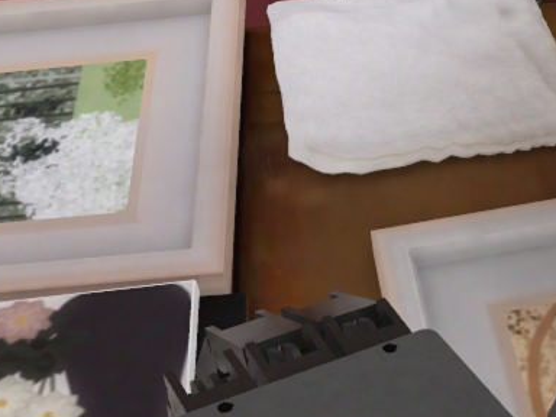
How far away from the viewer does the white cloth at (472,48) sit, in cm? about 75.7 cm
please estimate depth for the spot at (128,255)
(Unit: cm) about 63.0 cm
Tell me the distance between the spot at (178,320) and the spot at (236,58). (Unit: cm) about 20.8 cm
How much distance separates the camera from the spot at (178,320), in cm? about 59.2 cm
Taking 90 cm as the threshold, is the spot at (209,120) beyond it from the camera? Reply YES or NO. NO
